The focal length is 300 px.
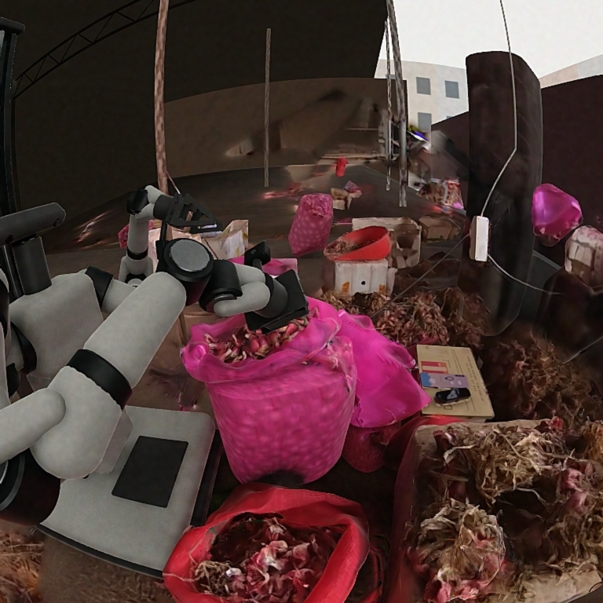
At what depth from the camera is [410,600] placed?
0.262 metres

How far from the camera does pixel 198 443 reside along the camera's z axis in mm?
683

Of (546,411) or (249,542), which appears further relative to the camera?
(546,411)

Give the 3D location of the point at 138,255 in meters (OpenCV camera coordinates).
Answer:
(-0.451, -0.127, 0.740)

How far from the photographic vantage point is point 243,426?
1.834 ft

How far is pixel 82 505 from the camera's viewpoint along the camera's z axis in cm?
44.6

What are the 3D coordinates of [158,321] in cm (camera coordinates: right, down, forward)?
(-13.3, 1.9, 25.8)

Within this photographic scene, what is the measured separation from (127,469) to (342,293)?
163.9 centimetres

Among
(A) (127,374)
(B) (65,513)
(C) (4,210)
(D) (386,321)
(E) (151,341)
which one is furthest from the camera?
(D) (386,321)

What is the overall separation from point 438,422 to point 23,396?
100.0cm

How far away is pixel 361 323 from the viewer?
3.465 feet

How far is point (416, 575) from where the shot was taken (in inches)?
11.44

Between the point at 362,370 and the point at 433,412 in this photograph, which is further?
the point at 362,370

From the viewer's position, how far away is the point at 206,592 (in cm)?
30.3

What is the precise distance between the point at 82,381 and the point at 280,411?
42.7cm

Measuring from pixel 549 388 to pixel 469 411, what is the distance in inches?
12.90

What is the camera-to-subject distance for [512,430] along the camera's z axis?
15.05 inches
